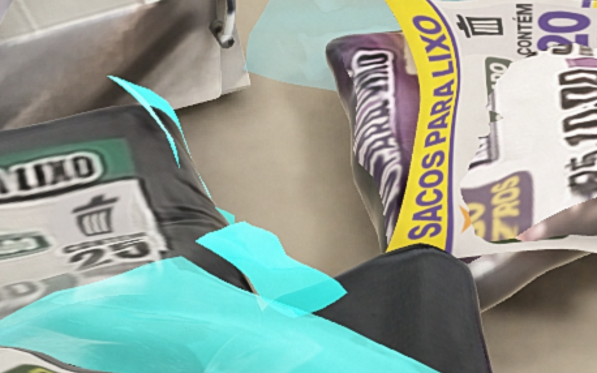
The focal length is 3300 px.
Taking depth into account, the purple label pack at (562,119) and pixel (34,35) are 7 in apart.
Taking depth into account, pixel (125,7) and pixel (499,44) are 5 in apart.
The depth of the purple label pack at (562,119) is 45 in.
